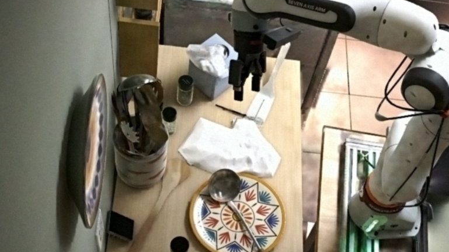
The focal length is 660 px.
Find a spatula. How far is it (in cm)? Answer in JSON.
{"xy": [258, 100], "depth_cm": 205.9}
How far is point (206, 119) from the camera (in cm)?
198.5
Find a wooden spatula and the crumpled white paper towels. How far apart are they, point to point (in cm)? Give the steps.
Wooden spatula: pixel (181, 171), depth ≈ 188.2 cm
Crumpled white paper towels: pixel (212, 146), depth ≈ 191.0 cm
Offset in the image plane ≈ 11.2 cm
Depth offset = 191.0 − 188.2 = 2.8 cm
Distance = √(offset in the image plane² + depth offset²) = √(11.2² + 2.8²) = 11.5 cm
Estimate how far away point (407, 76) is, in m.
1.374
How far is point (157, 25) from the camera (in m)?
1.600
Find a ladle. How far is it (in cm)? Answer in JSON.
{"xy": [134, 80], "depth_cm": 158.2}
